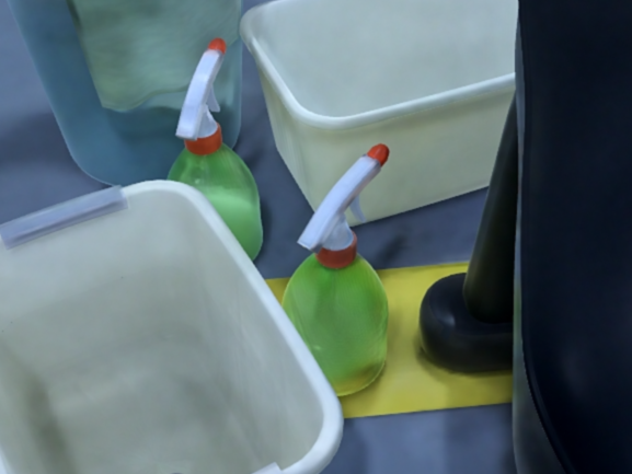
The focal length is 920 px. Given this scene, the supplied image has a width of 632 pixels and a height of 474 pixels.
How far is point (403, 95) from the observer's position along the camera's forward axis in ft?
3.228

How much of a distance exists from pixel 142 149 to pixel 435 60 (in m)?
0.326

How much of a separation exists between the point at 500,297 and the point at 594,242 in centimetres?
46.4

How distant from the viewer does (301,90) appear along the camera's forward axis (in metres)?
0.932

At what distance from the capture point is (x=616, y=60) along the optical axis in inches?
11.24

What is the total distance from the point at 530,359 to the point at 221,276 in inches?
18.47

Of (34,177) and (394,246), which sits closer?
(394,246)

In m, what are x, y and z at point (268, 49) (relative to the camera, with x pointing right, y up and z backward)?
(-0.045, 0.179, -0.887)

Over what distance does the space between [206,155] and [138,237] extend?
0.092m

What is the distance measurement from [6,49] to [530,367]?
100.5 cm

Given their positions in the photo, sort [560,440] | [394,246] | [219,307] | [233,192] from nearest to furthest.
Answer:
[560,440]
[219,307]
[233,192]
[394,246]

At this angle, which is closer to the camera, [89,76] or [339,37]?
[89,76]

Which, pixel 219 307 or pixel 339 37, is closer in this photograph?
pixel 219 307

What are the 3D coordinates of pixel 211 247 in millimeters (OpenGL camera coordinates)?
(-76, -8, -673)

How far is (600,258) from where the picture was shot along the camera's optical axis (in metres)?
0.226

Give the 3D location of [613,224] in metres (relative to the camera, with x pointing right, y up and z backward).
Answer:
(0.075, 0.003, -0.233)

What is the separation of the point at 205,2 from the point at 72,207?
20.6 cm

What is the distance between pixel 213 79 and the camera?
2.417 feet

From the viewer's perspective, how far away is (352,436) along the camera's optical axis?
705 mm

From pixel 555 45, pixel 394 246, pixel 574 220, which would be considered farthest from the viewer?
pixel 394 246

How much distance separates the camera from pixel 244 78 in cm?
104.2

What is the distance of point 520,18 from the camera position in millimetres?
342

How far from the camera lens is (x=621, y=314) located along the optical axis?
0.212 meters
